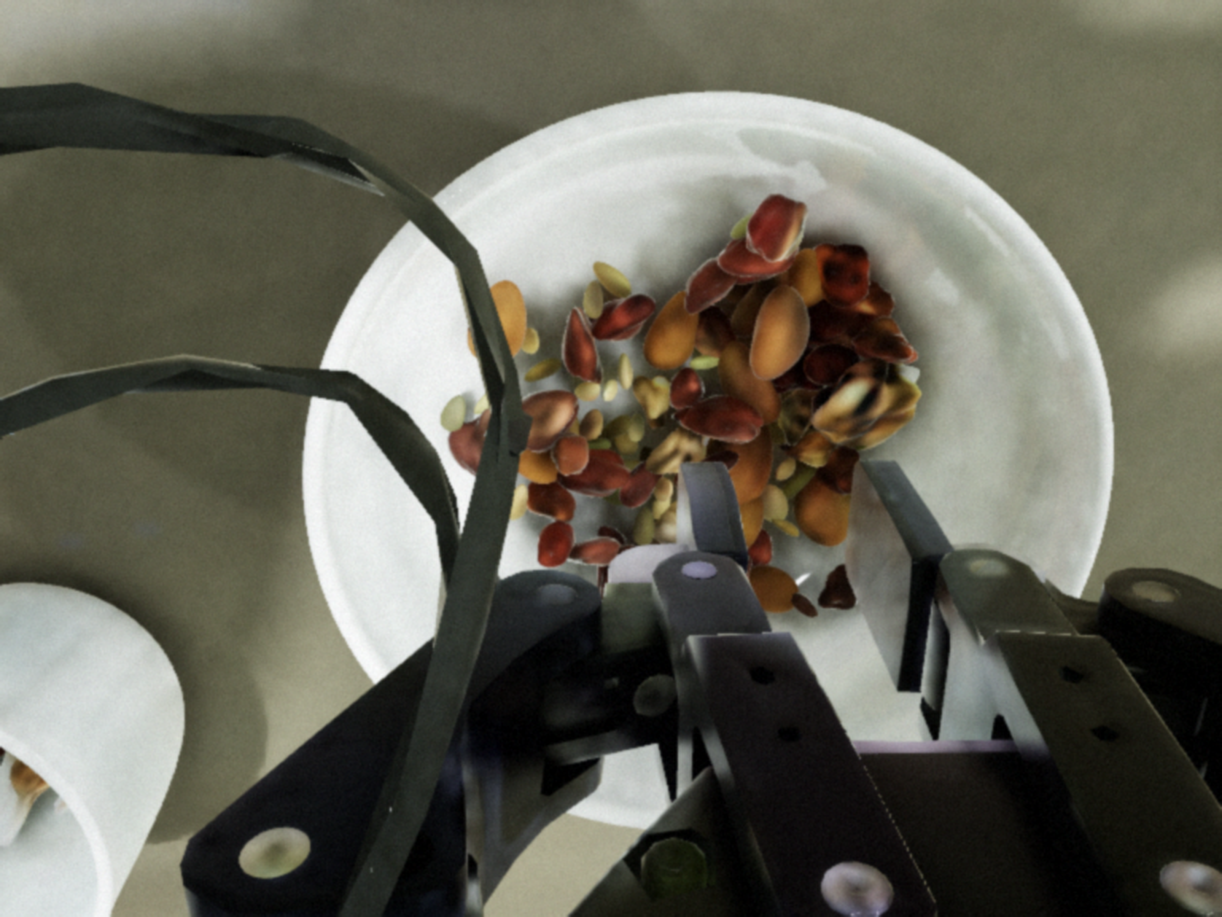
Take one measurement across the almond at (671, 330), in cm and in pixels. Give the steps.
True span ≈ 1.2 cm
Opposite edges: (655, 319), (695, 346)
Span in pixels = √((695 - 655)² + (346 - 319)²) = 48 px
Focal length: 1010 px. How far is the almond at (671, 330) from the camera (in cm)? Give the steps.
Distance from the camera = focal length × true span / span in pixels = 1010 × 1.2 / 48 = 25.2 cm
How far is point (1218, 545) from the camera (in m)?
0.293
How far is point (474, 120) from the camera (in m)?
0.248
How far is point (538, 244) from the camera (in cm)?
23.3
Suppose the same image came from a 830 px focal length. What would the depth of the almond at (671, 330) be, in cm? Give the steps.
Distance from the camera = focal length × true span / span in pixels = 830 × 1.2 / 48 = 20.8 cm
